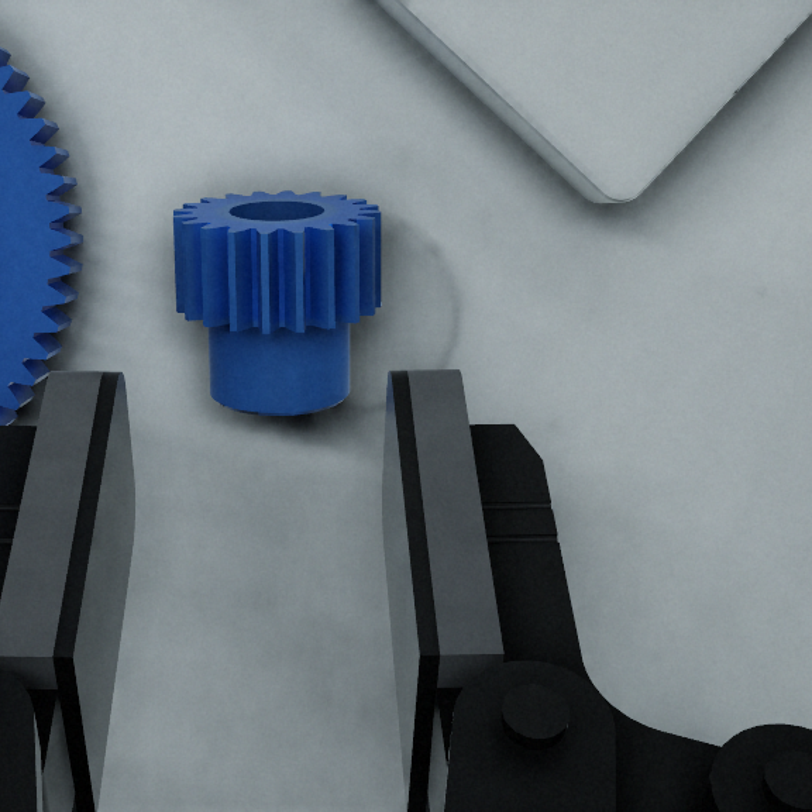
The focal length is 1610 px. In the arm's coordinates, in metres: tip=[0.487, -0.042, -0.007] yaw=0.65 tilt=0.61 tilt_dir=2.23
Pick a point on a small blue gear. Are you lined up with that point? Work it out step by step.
Small blue gear: at (315, 258)
Going straight down, the gripper lands at: (265, 437)
Gap right in the picture ≈ 0.005 m
Gap up in the picture ≈ 0.021 m
Picture right, in the arm's axes = (cos(yaw), sin(yaw)) = (cos(0.65), sin(0.65)) = (0.796, 0.605)
Picture up, in the arm's axes = (-sin(yaw), cos(yaw)) = (-0.605, 0.796)
Move = gap right × picture right + gap up × picture up = 0.005 × (0.796, 0.605) + 0.021 × (-0.605, 0.796) = (-0.009, 0.020) m
Goal = tip + move = (0.487, -0.042) + (-0.009, 0.020) = (0.478, -0.022) m
Distance to move = √((-0.009)² + 0.020²) = 0.022 m
Lined up (within 0.02 m)? 0.022 ≥ 0.02, so no
